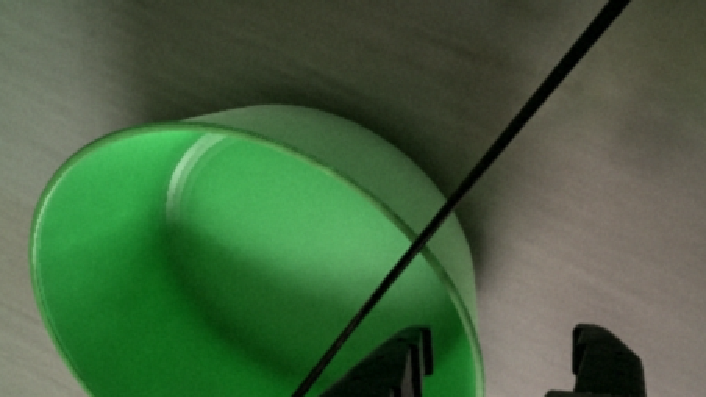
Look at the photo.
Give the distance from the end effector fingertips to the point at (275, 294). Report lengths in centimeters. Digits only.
7.7

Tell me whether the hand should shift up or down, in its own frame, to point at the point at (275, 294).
down

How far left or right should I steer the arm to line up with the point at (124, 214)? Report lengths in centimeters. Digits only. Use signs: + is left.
+9.5

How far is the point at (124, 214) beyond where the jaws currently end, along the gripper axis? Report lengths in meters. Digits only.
0.036

